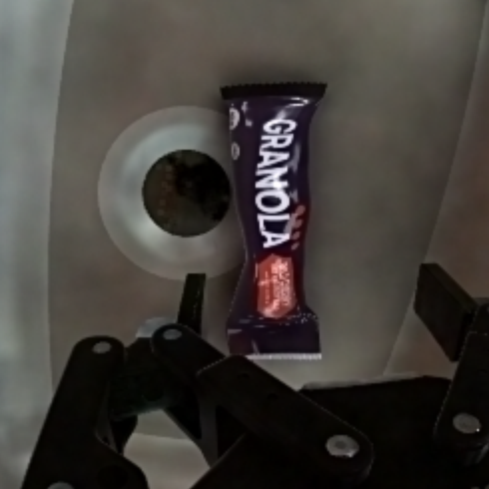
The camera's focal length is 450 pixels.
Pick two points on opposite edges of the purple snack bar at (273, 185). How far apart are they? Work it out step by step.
Actual size ≈ 13.5 cm
Edges: (273, 83), (273, 357)
Apparent size = 357 - 83 = 274 px
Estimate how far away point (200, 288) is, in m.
0.142
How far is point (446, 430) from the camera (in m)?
0.070
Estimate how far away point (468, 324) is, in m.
0.126
